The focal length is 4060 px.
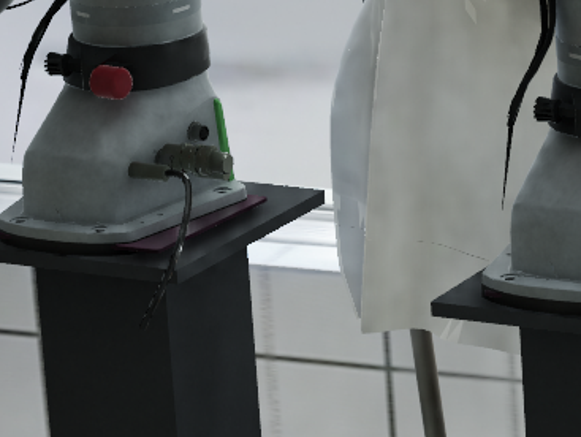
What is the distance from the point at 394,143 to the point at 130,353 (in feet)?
1.343

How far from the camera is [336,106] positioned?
12.282 feet

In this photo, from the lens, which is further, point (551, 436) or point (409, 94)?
point (409, 94)

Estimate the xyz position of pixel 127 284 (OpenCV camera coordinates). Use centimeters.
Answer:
(-13.6, 5.5, 338.6)

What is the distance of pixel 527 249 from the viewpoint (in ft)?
10.325

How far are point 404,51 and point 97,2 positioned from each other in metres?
0.389

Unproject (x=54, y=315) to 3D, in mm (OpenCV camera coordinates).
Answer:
(-199, 82, 3436)

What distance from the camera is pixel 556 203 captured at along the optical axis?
10.283 ft

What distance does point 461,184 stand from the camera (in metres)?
3.654

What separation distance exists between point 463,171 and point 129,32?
408 millimetres

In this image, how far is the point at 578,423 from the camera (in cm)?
319.6

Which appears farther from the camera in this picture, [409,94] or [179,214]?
[409,94]

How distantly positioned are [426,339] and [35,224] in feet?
2.815

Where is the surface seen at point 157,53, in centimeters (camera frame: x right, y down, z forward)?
(-11.1, -13.8, 338.6)

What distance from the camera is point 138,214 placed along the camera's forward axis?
132.65 inches

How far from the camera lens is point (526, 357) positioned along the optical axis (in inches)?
126.11

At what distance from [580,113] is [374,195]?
58.4 centimetres

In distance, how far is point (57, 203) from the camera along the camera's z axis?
3367 millimetres

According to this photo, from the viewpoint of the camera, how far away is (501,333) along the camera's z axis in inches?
143.30

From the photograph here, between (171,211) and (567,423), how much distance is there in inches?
15.77
